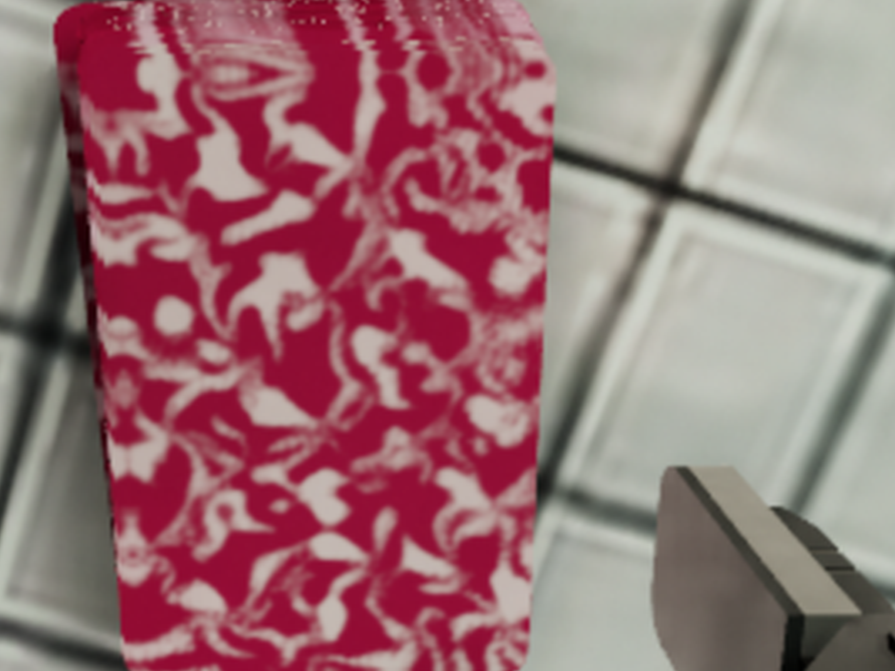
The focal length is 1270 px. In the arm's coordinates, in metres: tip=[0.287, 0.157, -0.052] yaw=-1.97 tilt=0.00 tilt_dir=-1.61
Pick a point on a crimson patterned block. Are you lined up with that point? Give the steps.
Crimson patterned block: pixel (296, 156)
Going straight down, the gripper lands at: (290, 464)
Offset right in the image ≈ 0.001 m
Offset up in the image ≈ 0.042 m
Image right, in the arm's axes = (cos(yaw), sin(yaw)) = (cos(-1.97), sin(-1.97)) = (-0.389, -0.921)
Image up, in the arm's axes = (-sin(yaw), cos(yaw)) = (0.921, -0.389)
Move = offset right × image right + offset up × image up = 0.001 × (-0.389, -0.921) + 0.042 × (0.921, -0.389) = (0.038, -0.017) m
Target = tip + move = (0.287, 0.157) + (0.038, -0.017) = (0.325, 0.140) m
Distance to move = √(0.038² + (-0.017)²) = 0.042 m
Lined up (within 0.02 m)? 0.042 ≥ 0.02, so no
